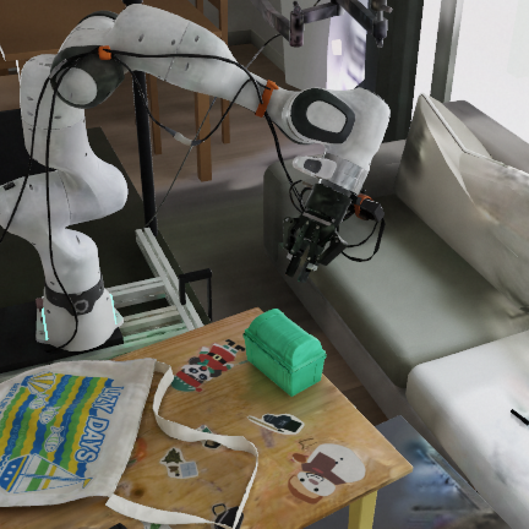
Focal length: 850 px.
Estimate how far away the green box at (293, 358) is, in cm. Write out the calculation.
True size ~ 15.9 cm
Edges: (251, 323), (319, 380)
Size in the image = sqrt((319 - 251)**2 + (380 - 323)**2) = 89 px
Distance from the camera = focal length * true size / size in the image = 850 * 15.9 / 89 = 151.9 cm
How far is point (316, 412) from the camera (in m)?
1.463
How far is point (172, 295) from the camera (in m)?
2.010
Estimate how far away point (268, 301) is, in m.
3.318
